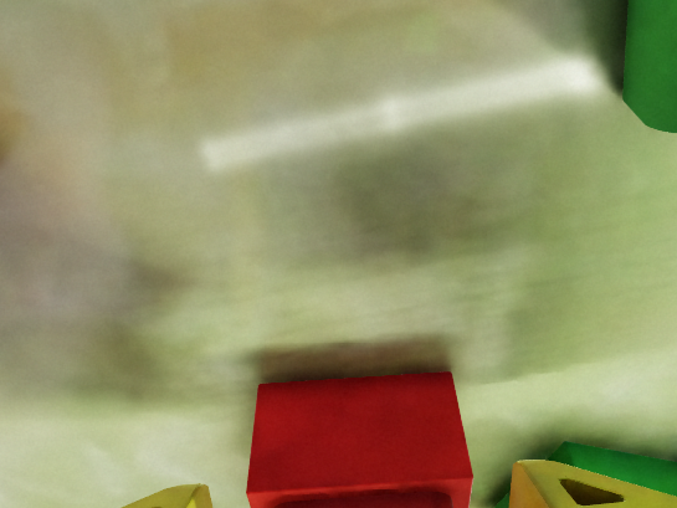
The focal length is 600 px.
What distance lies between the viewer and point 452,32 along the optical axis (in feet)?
0.209

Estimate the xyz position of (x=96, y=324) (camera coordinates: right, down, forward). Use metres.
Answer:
(-0.035, 0.010, 0.090)

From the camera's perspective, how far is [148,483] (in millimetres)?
117

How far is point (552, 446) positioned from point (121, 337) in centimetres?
8.0

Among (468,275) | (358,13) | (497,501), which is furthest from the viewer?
(497,501)

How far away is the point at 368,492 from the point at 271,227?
0.040 metres

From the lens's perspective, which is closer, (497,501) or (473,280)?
(473,280)

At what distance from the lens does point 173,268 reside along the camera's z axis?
0.084 meters

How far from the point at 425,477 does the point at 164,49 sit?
0.064 meters

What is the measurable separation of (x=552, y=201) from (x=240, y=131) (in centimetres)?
4.1

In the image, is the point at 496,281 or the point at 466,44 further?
the point at 496,281

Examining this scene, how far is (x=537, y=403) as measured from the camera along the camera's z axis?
0.104m

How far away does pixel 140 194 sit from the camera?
2.99 inches

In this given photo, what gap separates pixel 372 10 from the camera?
0.062 meters

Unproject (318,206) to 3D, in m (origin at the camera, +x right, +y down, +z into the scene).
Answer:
(-0.002, -0.006, 0.077)

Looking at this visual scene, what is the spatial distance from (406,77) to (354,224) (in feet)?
0.068

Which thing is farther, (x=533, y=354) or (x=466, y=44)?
(x=533, y=354)

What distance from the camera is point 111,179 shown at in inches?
2.94

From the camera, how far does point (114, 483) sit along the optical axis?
0.382ft

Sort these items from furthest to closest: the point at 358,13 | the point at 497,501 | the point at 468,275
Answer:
the point at 497,501, the point at 468,275, the point at 358,13

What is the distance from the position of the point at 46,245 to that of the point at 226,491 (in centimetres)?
6.4

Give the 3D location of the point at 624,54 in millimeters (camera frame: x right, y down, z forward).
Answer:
(32, -22, 65)

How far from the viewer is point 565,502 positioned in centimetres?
7.0
